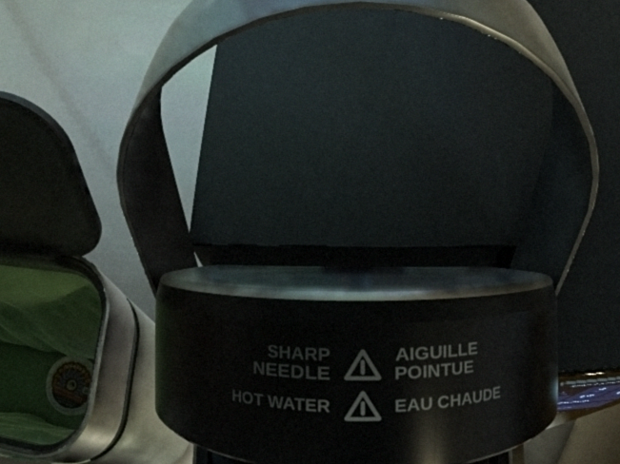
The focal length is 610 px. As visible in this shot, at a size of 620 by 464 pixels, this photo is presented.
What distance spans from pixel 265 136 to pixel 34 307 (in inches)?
10.59

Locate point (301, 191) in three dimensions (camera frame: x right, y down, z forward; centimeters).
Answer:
(-0.3, -1.4, 21.8)

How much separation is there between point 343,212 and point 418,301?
0.337 ft

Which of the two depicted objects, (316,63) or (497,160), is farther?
(316,63)

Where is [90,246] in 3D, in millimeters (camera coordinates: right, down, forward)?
(-120, 10, 319)

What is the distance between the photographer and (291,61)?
0.795ft

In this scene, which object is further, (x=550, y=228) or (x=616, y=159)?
(x=616, y=159)

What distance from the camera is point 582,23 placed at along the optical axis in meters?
0.247

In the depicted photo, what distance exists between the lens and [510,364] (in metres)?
0.120

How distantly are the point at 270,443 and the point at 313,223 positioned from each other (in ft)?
0.354

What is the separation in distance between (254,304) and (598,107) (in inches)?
7.15

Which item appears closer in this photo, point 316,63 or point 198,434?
point 198,434

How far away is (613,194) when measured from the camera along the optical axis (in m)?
0.212

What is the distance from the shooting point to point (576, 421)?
47.9 centimetres

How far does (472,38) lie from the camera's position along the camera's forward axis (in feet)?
0.801

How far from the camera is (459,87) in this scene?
0.768ft

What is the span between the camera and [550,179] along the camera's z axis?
0.543ft
